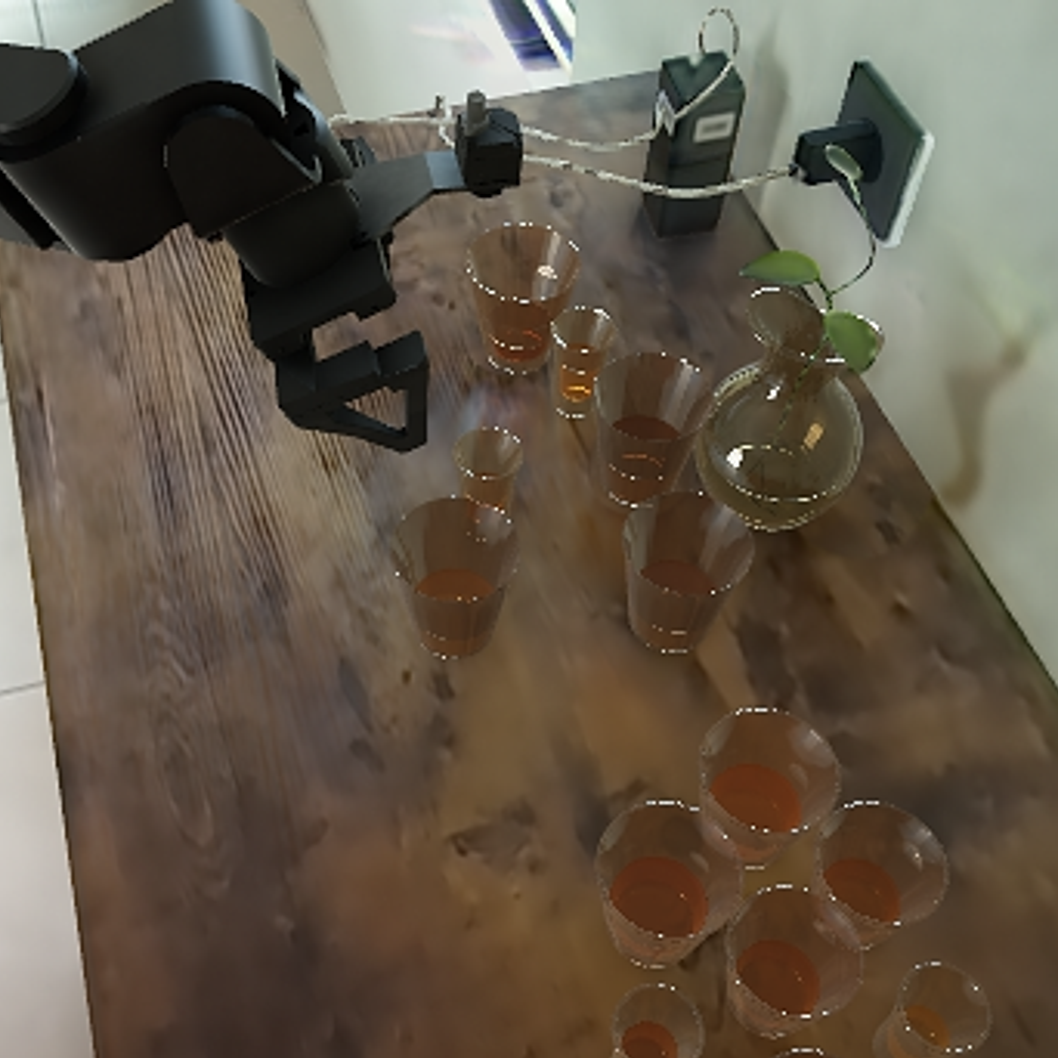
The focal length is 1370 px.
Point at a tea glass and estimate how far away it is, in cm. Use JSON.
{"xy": [778, 985], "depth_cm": 71.1}
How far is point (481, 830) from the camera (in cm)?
78.9
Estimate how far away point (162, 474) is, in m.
0.945
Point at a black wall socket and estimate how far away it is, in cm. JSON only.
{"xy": [889, 196], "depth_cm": 89.2}
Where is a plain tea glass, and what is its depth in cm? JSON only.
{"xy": [453, 552], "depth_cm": 85.7}
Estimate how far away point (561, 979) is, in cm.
73.8
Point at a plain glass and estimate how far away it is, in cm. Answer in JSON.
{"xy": [632, 397], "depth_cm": 92.1}
